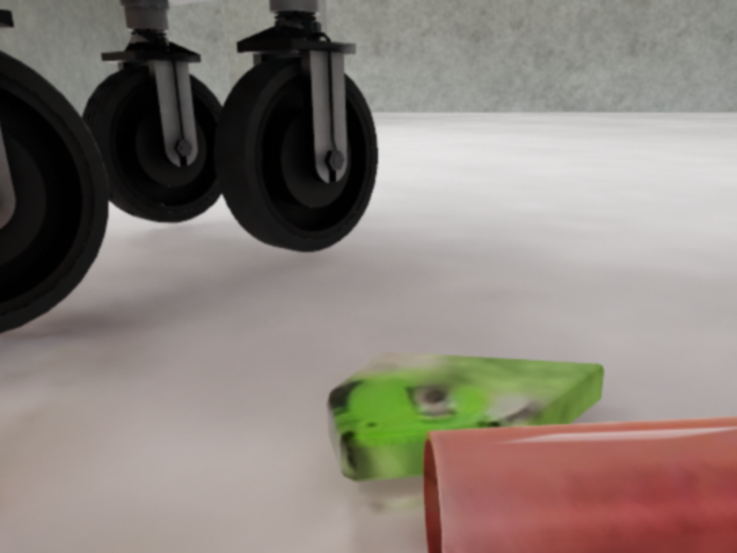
Query: Tell me the distance from the camera to the point at column 245, row 214. (in cm) Roughly is fine. Spell it out.
Result: fifty-eight centimetres
Query: How much distance separates the camera from the thin reddish pipe @ column 720, row 514? (in cm) Roughly is fine. Spell it out.
Result: seventeen centimetres
Query: Give the depth of the point at column 302, row 233 relative to the camera. (in cm) Roughly is fine. Spell it out.
Result: sixty-two centimetres
